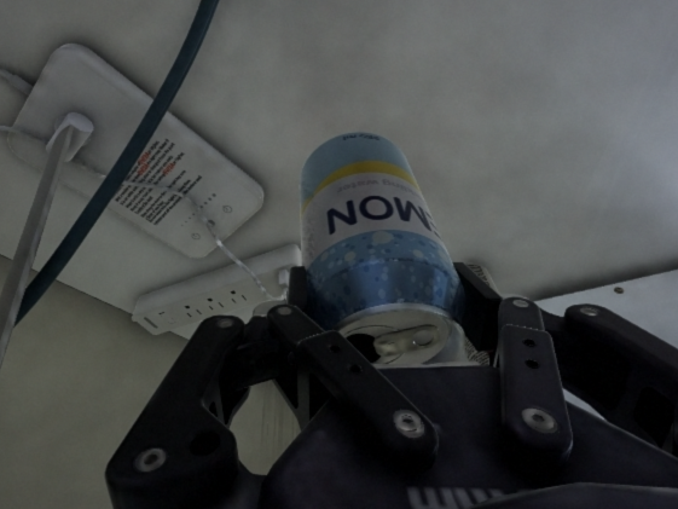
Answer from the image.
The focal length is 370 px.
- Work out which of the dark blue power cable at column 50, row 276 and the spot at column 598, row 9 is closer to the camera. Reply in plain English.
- For the dark blue power cable at column 50, row 276 versus the spot at column 598, row 9, closer to the camera is the dark blue power cable at column 50, row 276.
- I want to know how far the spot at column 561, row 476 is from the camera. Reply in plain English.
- The depth at the spot at column 561, row 476 is 2.9 inches.
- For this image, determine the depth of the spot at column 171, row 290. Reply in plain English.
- Measured from the camera, the spot at column 171, row 290 is 16.0 inches away.
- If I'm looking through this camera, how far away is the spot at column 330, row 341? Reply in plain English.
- The depth of the spot at column 330, row 341 is 3.8 inches.
